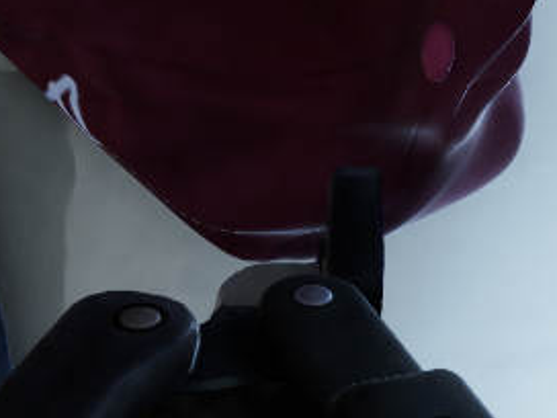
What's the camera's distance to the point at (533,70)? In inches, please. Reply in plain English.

The point at (533,70) sits 15.3 in from the camera.

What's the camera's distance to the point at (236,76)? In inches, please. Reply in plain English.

The point at (236,76) lies at roughly 12.8 in from the camera.

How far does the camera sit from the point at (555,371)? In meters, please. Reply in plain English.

From where the picture was taken, the point at (555,371) is about 0.448 m away.

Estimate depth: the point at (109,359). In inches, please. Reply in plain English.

Measured from the camera, the point at (109,359) is 4.3 in away.

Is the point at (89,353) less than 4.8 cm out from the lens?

no

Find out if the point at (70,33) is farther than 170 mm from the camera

yes

